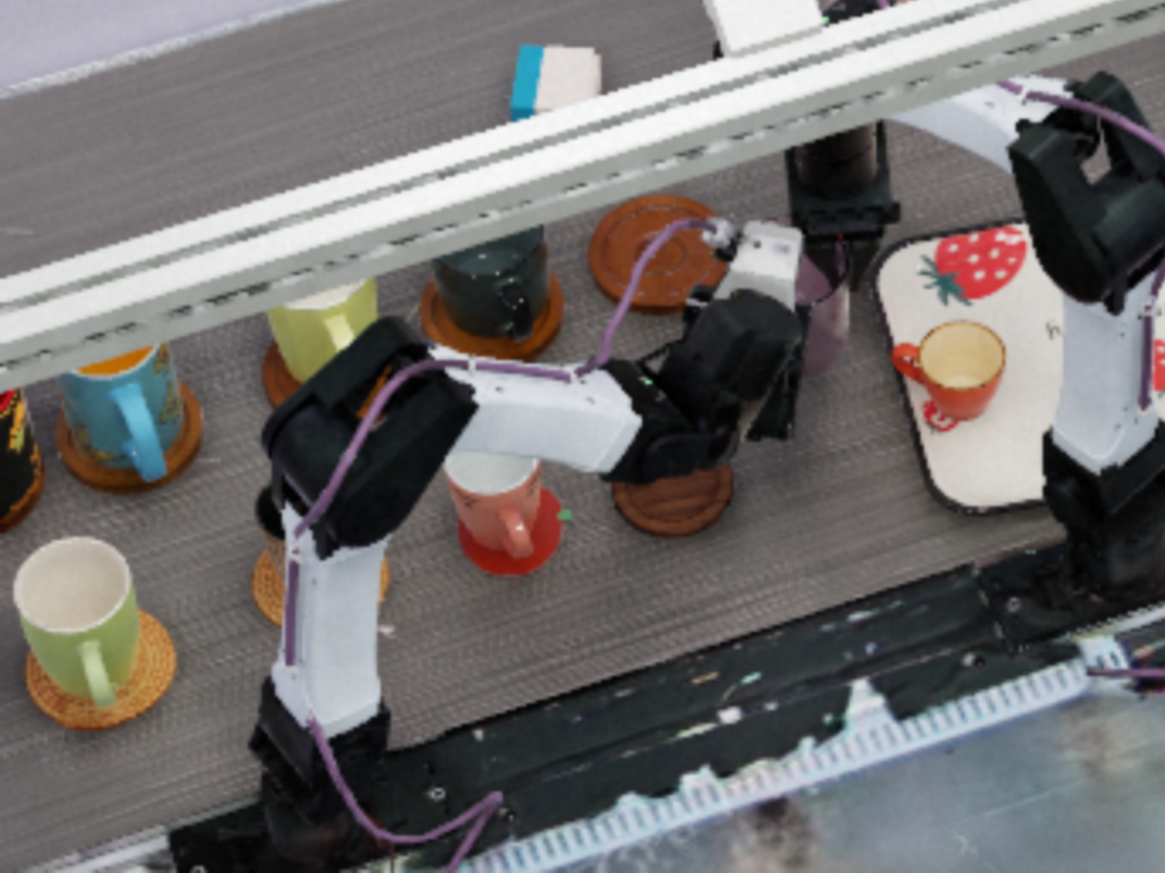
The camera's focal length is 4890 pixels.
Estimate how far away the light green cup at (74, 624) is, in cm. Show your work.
Physical size ≈ 7.9 cm
Opposite edges: (27, 637), (138, 609)
Size in pixels = sqrt((138 - 27)^2 + (637 - 609)^2) = 114 px
Depth = focal length * physical size / size in pixels = 4890 * 7.9 / 114 = 338.9 cm
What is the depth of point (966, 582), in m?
3.540
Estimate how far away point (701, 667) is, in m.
3.502
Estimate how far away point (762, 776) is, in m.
3.441
